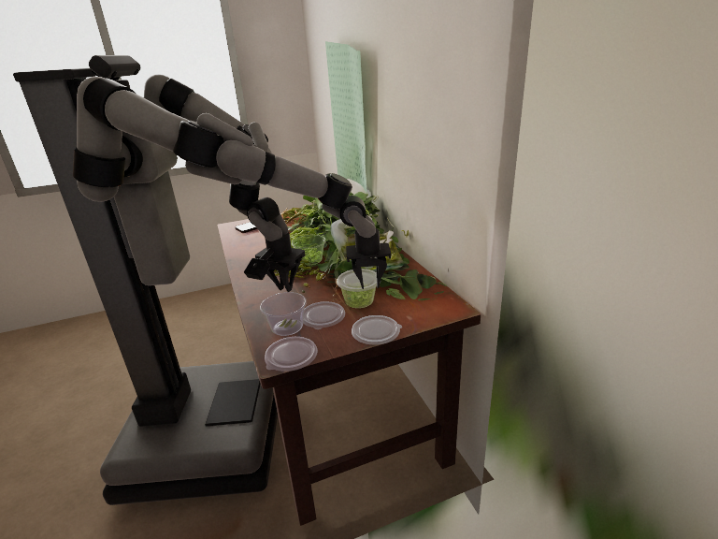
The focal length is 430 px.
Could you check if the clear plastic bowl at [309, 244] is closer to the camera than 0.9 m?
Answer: no
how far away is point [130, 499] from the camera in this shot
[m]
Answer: around 1.28 m
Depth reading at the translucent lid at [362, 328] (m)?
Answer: around 1.09 m
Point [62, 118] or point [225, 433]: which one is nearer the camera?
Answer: point [62, 118]
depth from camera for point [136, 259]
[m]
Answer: around 1.12 m
